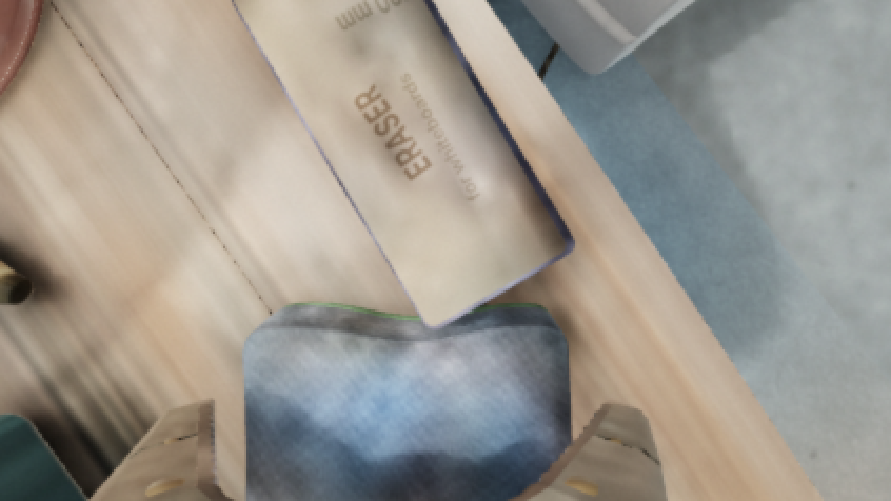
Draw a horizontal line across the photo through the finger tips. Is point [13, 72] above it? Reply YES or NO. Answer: YES
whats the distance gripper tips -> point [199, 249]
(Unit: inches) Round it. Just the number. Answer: 4
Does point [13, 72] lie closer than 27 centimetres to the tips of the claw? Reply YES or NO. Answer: YES
